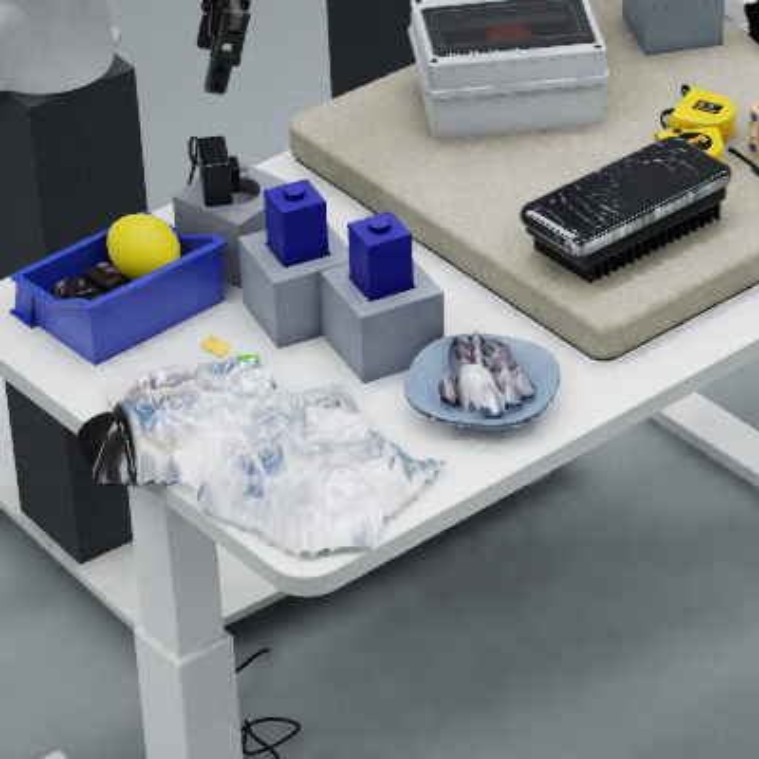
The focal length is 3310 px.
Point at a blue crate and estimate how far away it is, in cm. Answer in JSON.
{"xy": [128, 304], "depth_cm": 328.5}
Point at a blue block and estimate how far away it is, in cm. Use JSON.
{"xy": [374, 249], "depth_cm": 321.4}
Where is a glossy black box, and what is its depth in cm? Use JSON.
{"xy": [627, 190], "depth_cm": 335.8}
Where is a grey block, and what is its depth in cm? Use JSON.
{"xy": [296, 304], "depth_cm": 329.6}
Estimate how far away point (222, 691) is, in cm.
341.8
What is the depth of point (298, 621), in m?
4.087
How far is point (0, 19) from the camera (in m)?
3.673
